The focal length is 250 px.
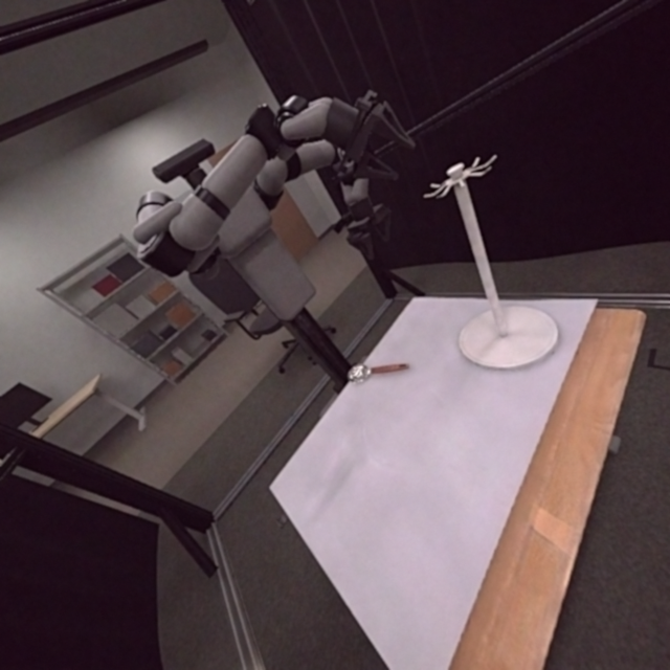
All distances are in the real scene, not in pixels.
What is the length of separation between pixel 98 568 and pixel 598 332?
2.227 m

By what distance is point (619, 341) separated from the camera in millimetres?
523

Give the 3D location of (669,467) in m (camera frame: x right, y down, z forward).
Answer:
(0.986, 0.390, 0.747)

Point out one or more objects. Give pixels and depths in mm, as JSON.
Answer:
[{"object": "egg separator", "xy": [373, 370], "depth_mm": 793}, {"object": "white utensil stand", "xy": [532, 339], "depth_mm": 594}]

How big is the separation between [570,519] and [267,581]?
4.187 ft

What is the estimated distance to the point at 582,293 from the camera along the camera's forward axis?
4.134 ft

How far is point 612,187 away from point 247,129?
1.698 metres

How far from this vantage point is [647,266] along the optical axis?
3.942 feet

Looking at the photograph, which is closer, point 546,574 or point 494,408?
point 546,574

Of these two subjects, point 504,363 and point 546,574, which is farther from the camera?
point 504,363

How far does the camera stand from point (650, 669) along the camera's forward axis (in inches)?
22.20

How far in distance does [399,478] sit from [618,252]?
68.28 inches

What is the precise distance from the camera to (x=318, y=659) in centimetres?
86.2

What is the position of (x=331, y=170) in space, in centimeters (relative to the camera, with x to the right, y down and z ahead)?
(-2.3, -105.8, 162.6)

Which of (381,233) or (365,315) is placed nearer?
(381,233)

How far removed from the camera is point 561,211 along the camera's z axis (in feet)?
4.486

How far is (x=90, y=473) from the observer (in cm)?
112.7

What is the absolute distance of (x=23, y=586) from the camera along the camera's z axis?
100.5 cm
